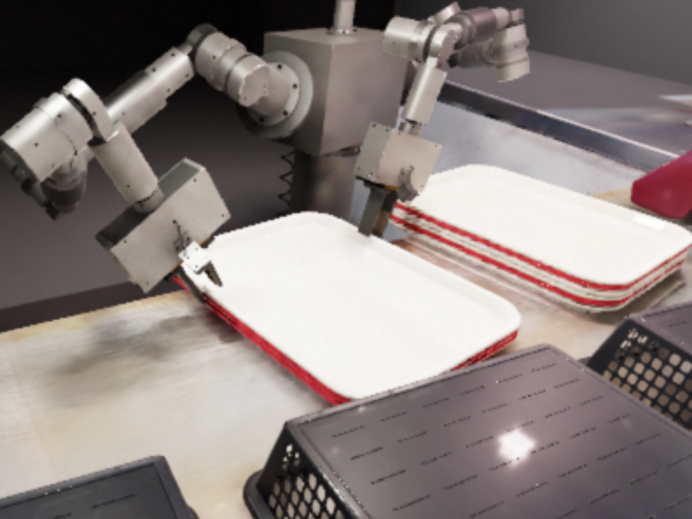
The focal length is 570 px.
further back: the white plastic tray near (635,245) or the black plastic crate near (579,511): The white plastic tray
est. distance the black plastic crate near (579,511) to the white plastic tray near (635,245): 0.730 metres
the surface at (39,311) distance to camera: 2.023 metres
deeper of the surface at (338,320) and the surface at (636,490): The surface at (338,320)
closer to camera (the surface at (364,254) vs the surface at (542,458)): The surface at (542,458)
